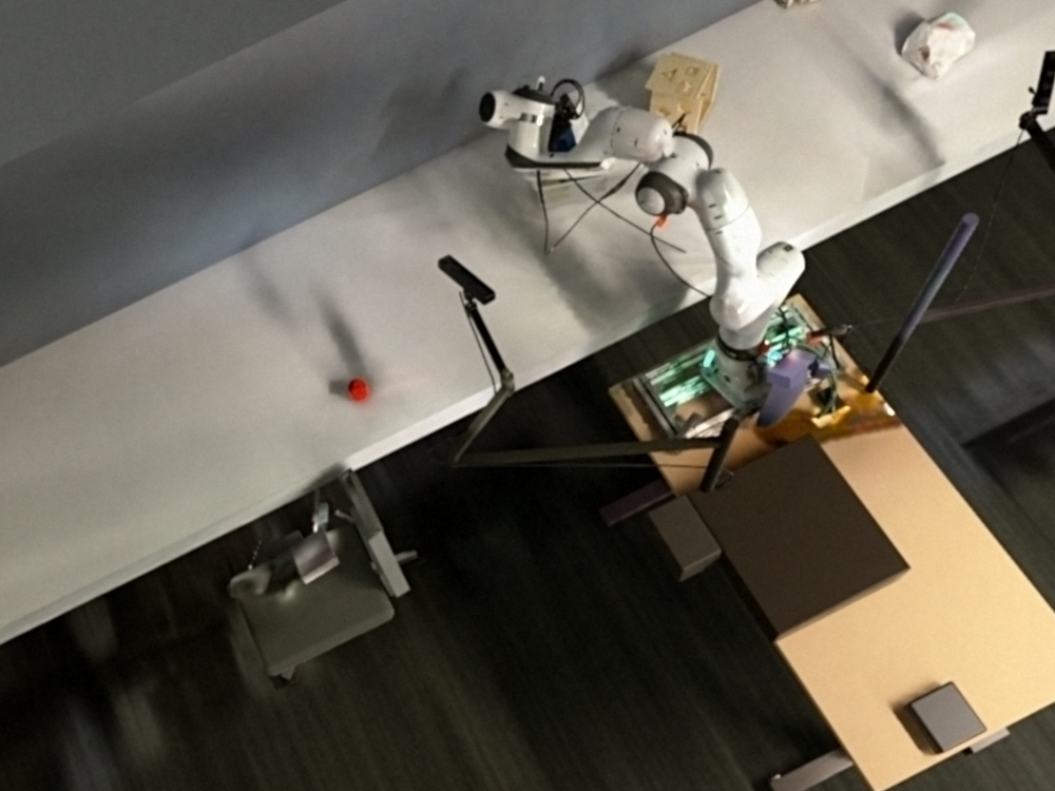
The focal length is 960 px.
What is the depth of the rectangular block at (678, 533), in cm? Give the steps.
Real size ≈ 19.4 cm
Endpoints: (661, 505), (702, 570)
Size in pixels = √((702 - 661)² + (570 - 505)²) = 77 px
Depth = focal length · real size / size in pixels = 960 · 19.4 / 77 = 241.9 cm
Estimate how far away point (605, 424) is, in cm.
363.6
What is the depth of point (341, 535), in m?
2.860
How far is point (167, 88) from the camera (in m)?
2.250
